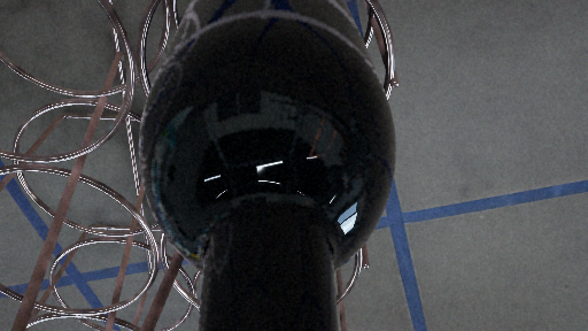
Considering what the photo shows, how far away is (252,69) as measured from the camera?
12.7 centimetres

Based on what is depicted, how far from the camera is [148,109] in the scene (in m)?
0.141

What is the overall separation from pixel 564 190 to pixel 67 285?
0.359m

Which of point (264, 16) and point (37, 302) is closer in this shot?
point (264, 16)

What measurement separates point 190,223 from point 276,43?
47mm

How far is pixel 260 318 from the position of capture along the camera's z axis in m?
0.094

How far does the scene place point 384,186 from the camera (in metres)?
0.137

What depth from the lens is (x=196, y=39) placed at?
0.143 m

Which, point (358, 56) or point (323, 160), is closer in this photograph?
point (323, 160)

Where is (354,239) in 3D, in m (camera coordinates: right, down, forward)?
(0.014, 0.018, 0.133)

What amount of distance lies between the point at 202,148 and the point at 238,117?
0.010 meters

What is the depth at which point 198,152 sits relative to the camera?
0.122 m

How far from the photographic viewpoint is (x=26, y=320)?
0.149 metres

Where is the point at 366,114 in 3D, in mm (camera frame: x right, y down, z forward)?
(18, -12, 133)

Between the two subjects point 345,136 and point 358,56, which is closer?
point 345,136

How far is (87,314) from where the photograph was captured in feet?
0.850
